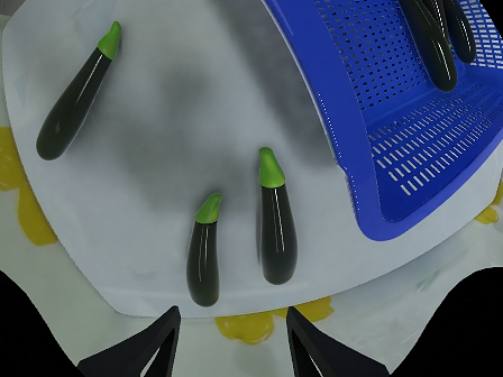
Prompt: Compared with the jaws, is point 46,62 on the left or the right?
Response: left

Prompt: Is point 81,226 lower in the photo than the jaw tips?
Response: no

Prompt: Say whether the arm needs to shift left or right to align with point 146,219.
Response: left

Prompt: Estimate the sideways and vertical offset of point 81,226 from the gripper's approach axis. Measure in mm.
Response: left 232 mm, down 16 mm

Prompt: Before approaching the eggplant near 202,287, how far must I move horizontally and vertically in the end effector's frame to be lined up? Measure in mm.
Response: left 38 mm, down 67 mm

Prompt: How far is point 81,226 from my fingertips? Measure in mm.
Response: 267 mm

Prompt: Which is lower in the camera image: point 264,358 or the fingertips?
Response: point 264,358

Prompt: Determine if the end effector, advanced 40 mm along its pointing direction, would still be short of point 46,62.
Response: yes

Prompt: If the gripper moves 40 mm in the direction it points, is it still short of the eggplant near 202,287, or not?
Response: yes

